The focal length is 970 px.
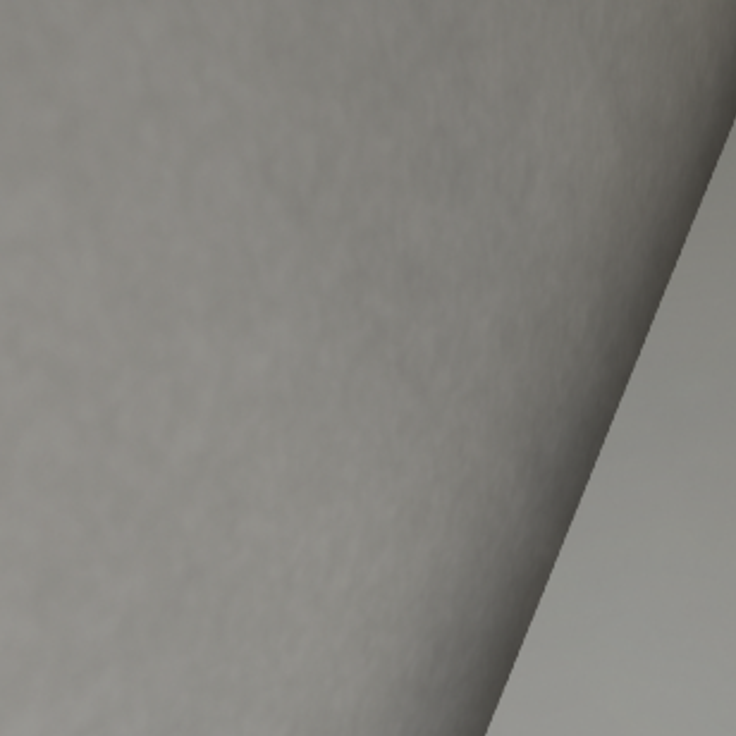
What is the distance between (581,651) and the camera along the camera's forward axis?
1.686ft

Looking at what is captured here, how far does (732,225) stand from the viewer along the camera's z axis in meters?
0.660

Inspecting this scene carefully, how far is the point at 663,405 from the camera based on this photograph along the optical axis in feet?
1.949

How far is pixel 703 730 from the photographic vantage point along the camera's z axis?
45.5 centimetres

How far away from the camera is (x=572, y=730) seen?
0.487m

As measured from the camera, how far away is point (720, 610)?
492 mm

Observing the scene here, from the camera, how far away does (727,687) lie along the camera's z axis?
464 millimetres

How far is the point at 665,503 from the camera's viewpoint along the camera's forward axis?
549 millimetres

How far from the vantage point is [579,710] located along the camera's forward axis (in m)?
0.492
